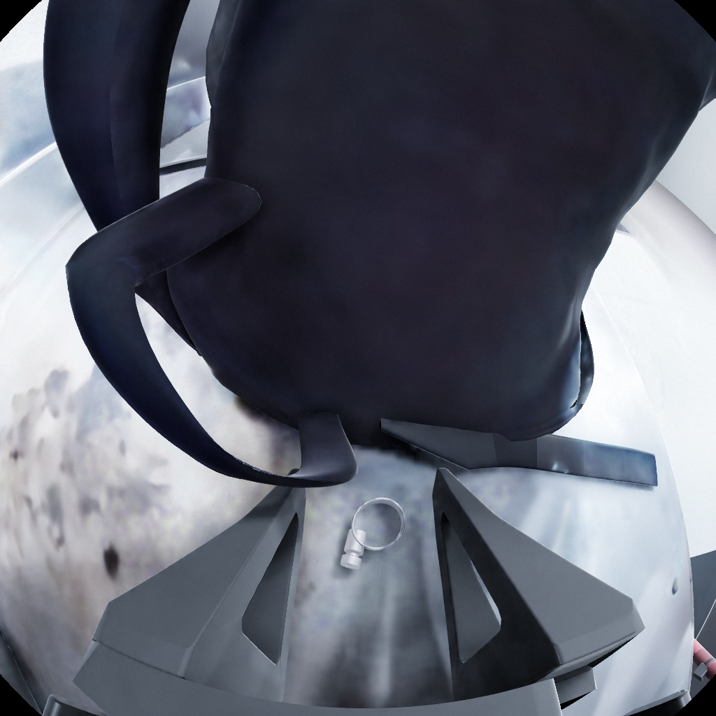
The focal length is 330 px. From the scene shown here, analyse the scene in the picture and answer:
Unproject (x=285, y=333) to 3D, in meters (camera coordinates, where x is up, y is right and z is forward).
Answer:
(0.008, -0.023, 0.101)

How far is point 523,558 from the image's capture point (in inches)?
1.97

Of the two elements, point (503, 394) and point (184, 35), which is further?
point (184, 35)

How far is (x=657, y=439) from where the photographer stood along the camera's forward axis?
0.122m

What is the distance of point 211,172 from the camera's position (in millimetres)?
88

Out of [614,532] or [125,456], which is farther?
[125,456]

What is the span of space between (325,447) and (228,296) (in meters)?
0.055

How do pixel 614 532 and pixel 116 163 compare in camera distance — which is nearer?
pixel 116 163

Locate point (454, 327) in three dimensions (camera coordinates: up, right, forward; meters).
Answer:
(0.010, 0.033, 0.109)

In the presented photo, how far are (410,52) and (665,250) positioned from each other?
6.460ft

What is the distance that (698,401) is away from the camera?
0.603m

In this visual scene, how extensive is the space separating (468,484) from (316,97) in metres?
0.142

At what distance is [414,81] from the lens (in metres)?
0.069

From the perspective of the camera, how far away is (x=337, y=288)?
96 millimetres

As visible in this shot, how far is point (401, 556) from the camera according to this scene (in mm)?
103

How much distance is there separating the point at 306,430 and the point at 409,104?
106 millimetres

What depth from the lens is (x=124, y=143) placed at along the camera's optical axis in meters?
0.071

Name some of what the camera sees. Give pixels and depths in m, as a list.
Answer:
- black bag (361, 263): 0.095 m
- metal hose clamp (353, 560): 0.096 m
